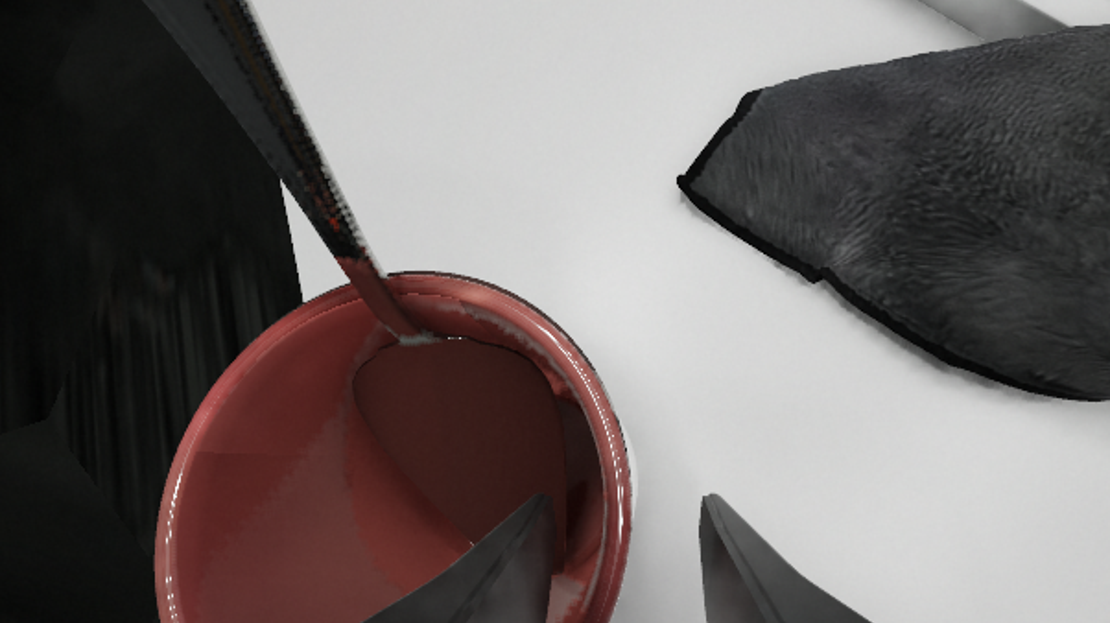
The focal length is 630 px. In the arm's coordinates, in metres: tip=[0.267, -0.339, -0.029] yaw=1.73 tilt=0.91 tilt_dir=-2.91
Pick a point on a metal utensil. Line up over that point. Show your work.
Metal utensil: at (496, 413)
Spot straight below the gripper: (633, 505)
Gap right in the picture ≈ -0.036 m
Gap up in the picture ≈ 0.018 m
Picture right, in the arm's axes = (cos(yaw), sin(yaw)) = (cos(1.73), sin(1.73)) = (-0.159, 0.987)
Picture up, in the arm's axes = (-sin(yaw), cos(yaw)) = (-0.987, -0.159)
Move = gap right × picture right + gap up × picture up = -0.036 × (-0.159, 0.987) + 0.018 × (-0.987, -0.159) = (-0.012, -0.038) m
Goal = tip + move = (0.267, -0.339) + (-0.012, -0.038) = (0.255, -0.377) m
Distance to move = √((-0.012)² + (-0.038)²) = 0.040 m
Lined up to begin with (within 0.02 m)? 0.040 ≥ 0.02, so no
